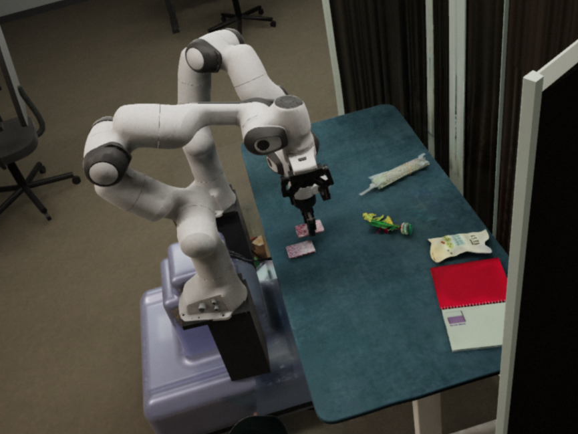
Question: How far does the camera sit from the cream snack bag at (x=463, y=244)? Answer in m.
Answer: 1.83 m

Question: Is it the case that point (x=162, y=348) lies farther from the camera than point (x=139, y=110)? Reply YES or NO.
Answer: YES

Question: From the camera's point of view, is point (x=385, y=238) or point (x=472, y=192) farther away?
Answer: point (x=472, y=192)

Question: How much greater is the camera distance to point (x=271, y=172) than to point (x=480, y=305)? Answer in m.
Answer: 0.68 m

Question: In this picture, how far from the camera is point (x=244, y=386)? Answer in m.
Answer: 2.08 m

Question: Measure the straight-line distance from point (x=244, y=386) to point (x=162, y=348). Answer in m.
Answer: 0.39 m

